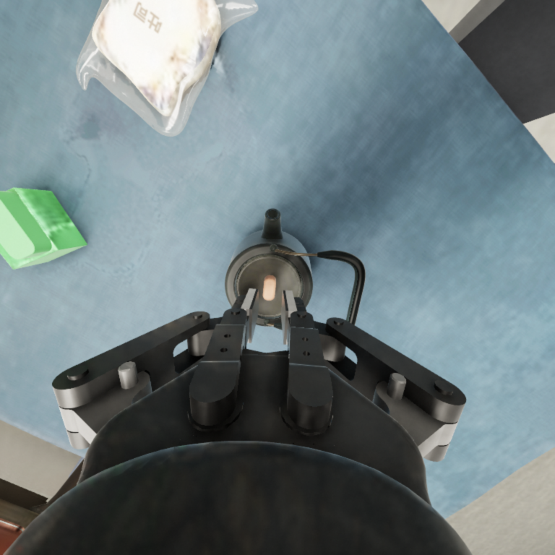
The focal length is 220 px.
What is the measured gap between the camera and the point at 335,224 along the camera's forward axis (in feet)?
0.793

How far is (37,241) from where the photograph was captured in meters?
0.198

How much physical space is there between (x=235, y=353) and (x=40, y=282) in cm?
32.8

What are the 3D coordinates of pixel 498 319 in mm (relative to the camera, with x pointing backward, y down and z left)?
(-278, 53, -284)

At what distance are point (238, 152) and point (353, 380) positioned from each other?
8.85 inches

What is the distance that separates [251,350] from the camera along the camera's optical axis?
88 millimetres

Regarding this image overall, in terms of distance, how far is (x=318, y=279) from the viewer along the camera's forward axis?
0.855 feet

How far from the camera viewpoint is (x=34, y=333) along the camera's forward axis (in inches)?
11.03

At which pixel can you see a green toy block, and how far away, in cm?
[29, 228], 19.7 cm

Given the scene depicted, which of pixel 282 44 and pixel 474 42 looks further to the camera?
pixel 474 42

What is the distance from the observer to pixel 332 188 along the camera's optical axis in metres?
0.231

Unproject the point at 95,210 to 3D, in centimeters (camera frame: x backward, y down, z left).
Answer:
(-23.6, -7.3, 19.8)

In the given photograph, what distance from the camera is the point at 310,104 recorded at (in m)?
0.208

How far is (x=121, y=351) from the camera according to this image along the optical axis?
8.0 centimetres

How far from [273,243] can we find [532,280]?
0.326m

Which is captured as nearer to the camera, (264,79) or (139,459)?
(139,459)

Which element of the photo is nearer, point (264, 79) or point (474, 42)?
point (264, 79)

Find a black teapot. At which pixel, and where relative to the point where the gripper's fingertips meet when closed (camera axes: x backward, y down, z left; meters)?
(274, 244), offset (-0.024, -0.047, -0.003)

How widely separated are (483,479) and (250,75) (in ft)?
2.203
